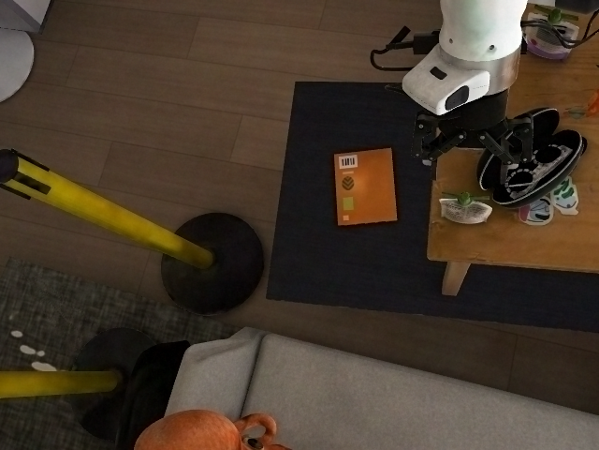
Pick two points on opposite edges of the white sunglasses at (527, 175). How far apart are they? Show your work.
True span ≈ 10.9 cm
Edges: (509, 193), (559, 146)
Span in pixels = √((559 - 509)² + (193 - 146)²) = 69 px
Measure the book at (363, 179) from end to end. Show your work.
True span ≈ 19.4 cm
Edges: (361, 151), (367, 222)
Span in pixels = √((367 - 361)² + (222 - 151)²) = 71 px
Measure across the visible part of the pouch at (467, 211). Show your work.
True span ≈ 7.3 cm
Edges: (441, 208), (490, 214)
Span in pixels = √((490 - 441)² + (214 - 208)²) = 49 px
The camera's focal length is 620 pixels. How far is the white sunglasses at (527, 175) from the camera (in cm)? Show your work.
Distance from the camera = focal length × true span / span in pixels = 620 × 10.9 / 69 = 97.9 cm
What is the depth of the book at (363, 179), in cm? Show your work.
Distance from the camera = focal length × true span / span in pixels = 620 × 19.4 / 71 = 169.4 cm
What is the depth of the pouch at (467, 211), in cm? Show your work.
Distance from the camera = focal length × true span / span in pixels = 620 × 7.3 / 49 = 92.4 cm
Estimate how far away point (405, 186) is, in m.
1.568
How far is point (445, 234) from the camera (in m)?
0.981
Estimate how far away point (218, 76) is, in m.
2.241
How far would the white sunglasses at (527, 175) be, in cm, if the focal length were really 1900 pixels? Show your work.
Distance from the camera = focal length × true span / span in pixels = 1900 × 10.9 / 69 = 300.1 cm
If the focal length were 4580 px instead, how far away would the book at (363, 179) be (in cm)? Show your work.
Distance from the camera = focal length × true span / span in pixels = 4580 × 19.4 / 71 = 1251.4 cm
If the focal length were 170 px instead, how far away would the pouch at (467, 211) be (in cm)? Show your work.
Distance from the camera = focal length × true span / span in pixels = 170 × 7.3 / 49 = 25.3 cm
